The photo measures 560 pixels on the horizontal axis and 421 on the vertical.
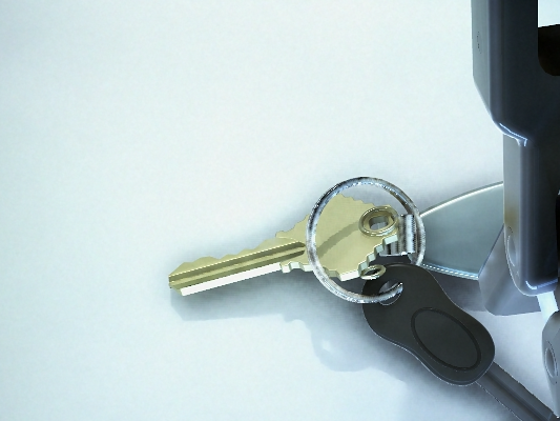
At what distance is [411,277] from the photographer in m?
0.317

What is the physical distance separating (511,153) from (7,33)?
191 mm

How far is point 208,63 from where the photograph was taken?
1.125 feet

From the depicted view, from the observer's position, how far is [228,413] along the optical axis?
0.320 m

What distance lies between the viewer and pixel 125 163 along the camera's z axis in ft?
1.103

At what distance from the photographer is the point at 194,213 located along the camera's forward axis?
0.333 meters

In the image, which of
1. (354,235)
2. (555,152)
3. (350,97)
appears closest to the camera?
(555,152)

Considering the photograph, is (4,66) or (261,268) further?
(4,66)

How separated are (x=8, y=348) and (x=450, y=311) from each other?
0.098 meters

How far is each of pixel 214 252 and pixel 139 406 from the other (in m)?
0.039

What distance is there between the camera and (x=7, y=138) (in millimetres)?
338

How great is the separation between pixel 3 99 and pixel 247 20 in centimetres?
6.0

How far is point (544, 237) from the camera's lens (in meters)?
0.184

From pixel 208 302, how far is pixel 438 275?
5.2cm

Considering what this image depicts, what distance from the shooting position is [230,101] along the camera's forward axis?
13.39 inches

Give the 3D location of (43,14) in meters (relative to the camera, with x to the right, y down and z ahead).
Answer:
(-0.056, -0.047, 0.347)

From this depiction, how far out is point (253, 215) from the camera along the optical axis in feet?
1.091

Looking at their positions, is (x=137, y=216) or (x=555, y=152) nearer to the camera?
(x=555, y=152)

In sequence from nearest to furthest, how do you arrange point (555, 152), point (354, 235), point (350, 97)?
point (555, 152) → point (354, 235) → point (350, 97)

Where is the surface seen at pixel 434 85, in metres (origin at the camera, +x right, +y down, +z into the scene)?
(0.036, -0.029, 0.341)

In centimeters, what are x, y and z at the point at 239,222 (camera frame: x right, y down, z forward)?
(-0.9, 0.3, 33.2)

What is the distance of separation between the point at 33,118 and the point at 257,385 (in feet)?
0.269
